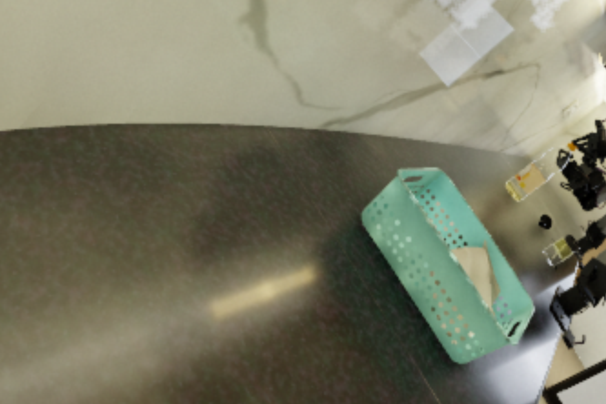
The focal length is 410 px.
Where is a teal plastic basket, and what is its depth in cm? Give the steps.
Position in the image: (406, 217)
Endpoints: (393, 178), (503, 347)
Size in pixels = sqrt((503 - 393)^2 + (347 - 178)^2) = 202 px
Real size ≈ 24.6 cm
Distance from the camera = focal length * real size / size in pixels = 410 * 24.6 / 202 = 49.9 cm
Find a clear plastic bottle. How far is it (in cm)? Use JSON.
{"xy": [523, 188], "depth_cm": 126.9}
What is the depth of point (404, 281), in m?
0.523
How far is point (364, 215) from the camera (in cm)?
53.7
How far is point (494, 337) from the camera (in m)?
0.469
